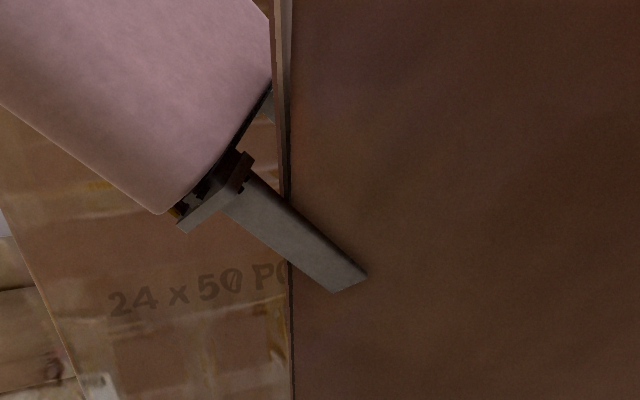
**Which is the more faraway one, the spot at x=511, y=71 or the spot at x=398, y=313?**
The spot at x=398, y=313

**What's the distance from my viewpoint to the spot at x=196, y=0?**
~19.5 cm

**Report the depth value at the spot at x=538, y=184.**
~16.5 cm

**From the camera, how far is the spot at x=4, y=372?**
~70.8 cm

